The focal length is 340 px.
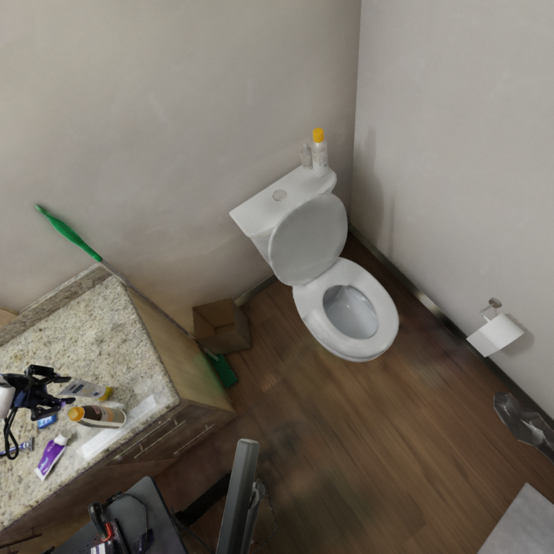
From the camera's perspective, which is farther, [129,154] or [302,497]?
[302,497]

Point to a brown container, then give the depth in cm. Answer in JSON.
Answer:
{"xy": [224, 311], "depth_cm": 181.9}

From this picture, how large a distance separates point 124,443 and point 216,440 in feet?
2.738

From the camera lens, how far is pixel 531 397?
149.9cm

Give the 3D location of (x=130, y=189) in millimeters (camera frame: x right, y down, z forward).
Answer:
(-456, -274, 1045)

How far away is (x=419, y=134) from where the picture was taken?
114.6 cm

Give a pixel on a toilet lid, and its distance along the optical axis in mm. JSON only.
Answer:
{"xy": [315, 227], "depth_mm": 1323}

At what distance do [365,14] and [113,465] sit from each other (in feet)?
5.614

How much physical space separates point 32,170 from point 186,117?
16.73 inches

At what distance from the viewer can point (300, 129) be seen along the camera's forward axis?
4.165ft

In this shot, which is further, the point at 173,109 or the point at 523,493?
the point at 523,493

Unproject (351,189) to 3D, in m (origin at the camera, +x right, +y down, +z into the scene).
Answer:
(0.400, -0.467, 1.793)

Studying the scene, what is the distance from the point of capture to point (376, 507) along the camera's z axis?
1497 mm

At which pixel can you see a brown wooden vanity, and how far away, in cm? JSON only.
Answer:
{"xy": [215, 423], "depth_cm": 157.5}

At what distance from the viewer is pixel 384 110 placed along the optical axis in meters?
1.222

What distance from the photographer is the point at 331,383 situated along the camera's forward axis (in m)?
1.758

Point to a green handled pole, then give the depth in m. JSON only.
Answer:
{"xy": [72, 236], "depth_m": 0.999}

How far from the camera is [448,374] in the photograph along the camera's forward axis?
168.4 cm

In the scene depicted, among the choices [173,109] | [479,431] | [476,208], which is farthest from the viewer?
[479,431]

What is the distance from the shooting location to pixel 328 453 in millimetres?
1620

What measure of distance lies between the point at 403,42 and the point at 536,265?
789 millimetres
